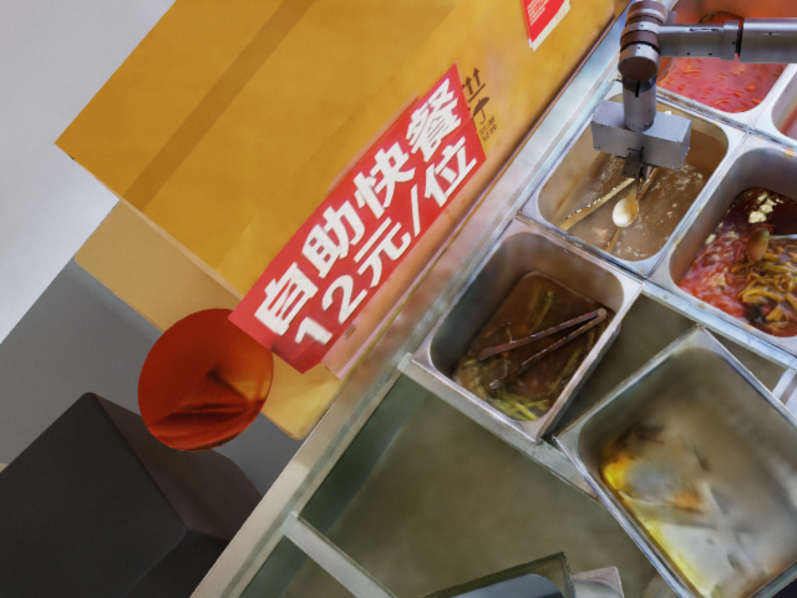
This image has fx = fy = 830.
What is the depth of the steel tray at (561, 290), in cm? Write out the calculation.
Real size ≈ 32.4 cm
Edges: (474, 403), (580, 249)
Size in pixels = √((580 − 474)² + (403 − 249)²) = 187 px
Depth = focal length × real size / size in pixels = 830 × 32.4 / 187 = 143.8 cm
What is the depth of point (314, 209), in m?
1.226
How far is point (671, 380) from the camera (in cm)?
123.9
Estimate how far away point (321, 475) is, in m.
1.417
